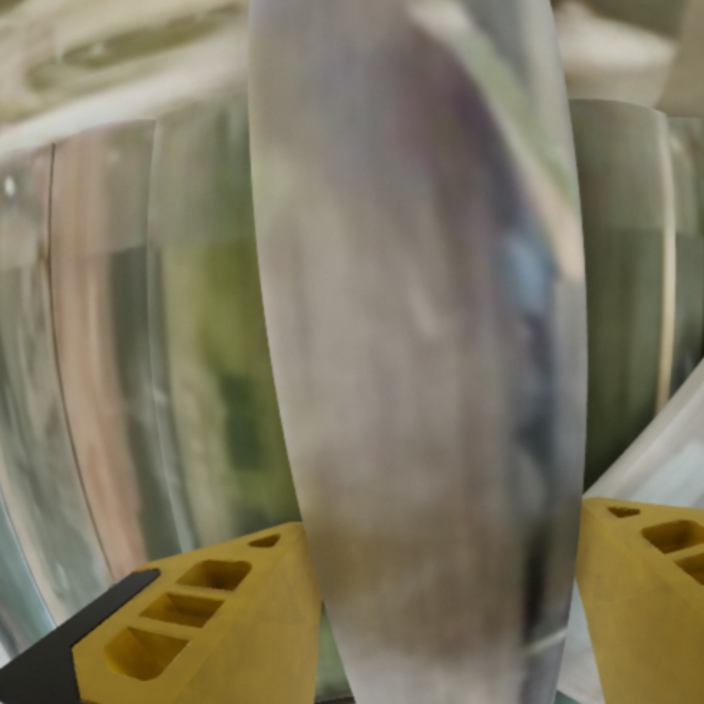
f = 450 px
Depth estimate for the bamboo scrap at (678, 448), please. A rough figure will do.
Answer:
~10 centimetres
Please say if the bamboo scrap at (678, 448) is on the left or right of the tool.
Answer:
right
